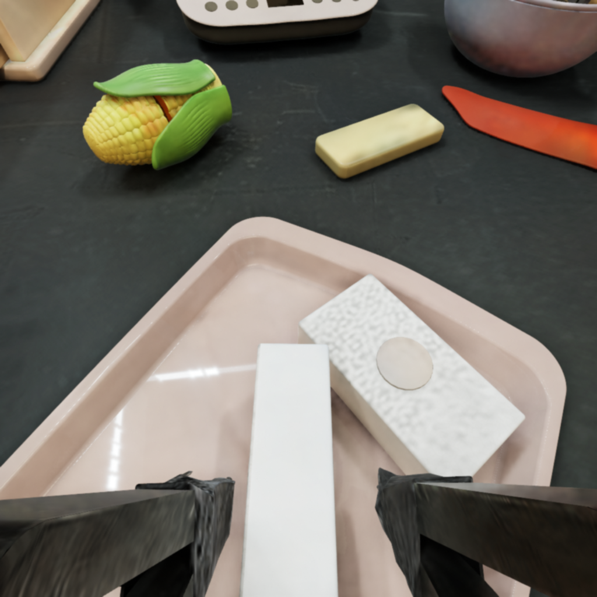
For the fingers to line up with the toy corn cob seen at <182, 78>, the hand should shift 59 mm left.
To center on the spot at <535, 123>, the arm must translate right.
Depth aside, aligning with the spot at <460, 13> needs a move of 107 mm right and 250 mm up.
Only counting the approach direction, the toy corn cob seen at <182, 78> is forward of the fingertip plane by 72 mm.
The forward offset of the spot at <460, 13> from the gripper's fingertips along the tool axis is 130 mm.
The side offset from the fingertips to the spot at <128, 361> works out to 64 mm left.
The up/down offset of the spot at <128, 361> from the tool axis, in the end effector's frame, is 33 mm up.
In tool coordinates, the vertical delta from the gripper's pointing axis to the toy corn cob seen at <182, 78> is 168 mm up.
